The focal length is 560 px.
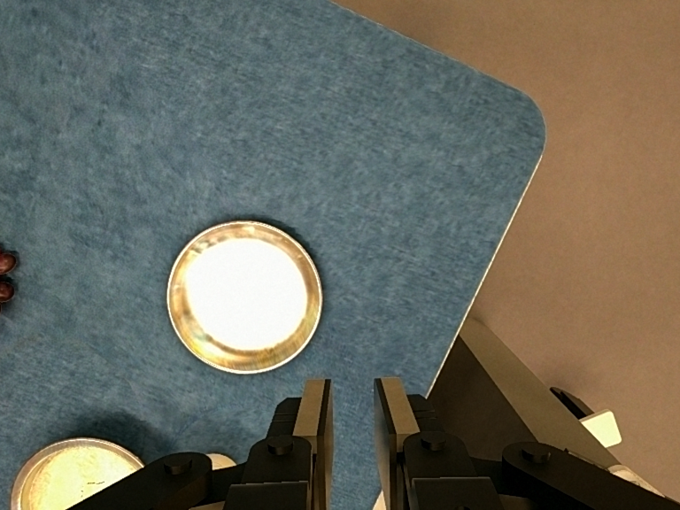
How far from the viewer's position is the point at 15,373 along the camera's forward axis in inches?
20.81

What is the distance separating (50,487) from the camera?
0.523 meters

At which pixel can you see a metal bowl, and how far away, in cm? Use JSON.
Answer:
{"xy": [22, 496], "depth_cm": 50.8}

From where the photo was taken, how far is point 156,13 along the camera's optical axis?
0.484m

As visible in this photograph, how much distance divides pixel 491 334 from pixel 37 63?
951 mm

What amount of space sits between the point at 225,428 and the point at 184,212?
20.7 centimetres

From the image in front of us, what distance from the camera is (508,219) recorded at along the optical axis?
507mm

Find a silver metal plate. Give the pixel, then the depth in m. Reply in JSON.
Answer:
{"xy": [219, 315], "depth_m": 0.519}

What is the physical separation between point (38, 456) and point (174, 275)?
0.648ft

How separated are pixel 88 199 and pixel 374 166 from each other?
259mm

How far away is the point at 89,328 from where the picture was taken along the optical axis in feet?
1.714

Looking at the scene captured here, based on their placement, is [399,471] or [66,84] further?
[66,84]

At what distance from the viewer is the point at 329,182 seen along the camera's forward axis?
503 mm

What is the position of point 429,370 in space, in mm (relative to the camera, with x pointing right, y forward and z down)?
(85, 526, 109)

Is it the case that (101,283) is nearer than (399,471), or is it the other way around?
(399,471)

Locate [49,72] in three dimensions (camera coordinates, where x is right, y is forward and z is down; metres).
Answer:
(-0.252, 0.491, -0.159)

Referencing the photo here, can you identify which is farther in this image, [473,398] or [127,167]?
[473,398]

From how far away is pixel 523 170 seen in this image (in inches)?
19.69

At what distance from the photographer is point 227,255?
1.678 feet
